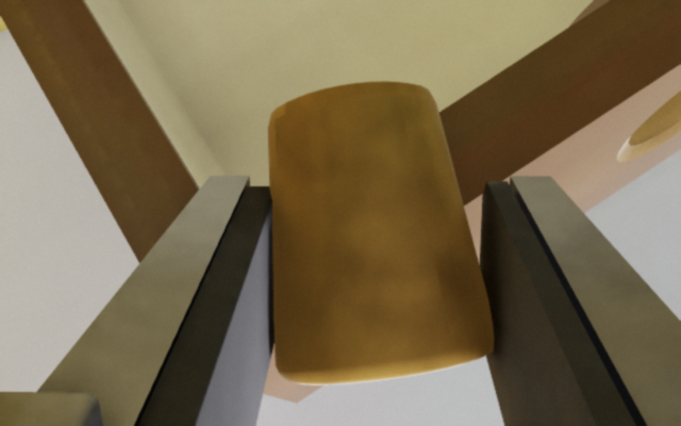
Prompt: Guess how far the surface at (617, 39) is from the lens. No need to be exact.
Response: about 5 inches

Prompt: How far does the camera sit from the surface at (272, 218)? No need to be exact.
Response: about 3 inches

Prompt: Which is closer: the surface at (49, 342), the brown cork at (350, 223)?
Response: the brown cork at (350, 223)

